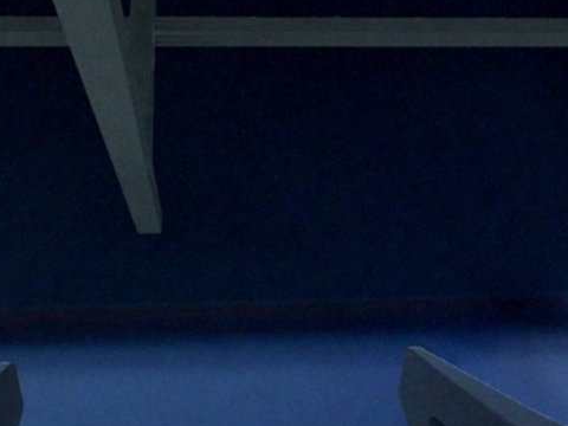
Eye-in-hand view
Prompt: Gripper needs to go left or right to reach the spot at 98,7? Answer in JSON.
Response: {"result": "left"}

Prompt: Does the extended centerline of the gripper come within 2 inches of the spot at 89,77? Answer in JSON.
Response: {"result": false}

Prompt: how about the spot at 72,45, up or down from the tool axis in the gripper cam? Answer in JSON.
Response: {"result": "up"}

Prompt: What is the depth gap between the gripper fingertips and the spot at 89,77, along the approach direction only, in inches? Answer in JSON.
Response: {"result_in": 13.2}

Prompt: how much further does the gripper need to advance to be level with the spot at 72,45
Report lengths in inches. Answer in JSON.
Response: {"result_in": 12.1}

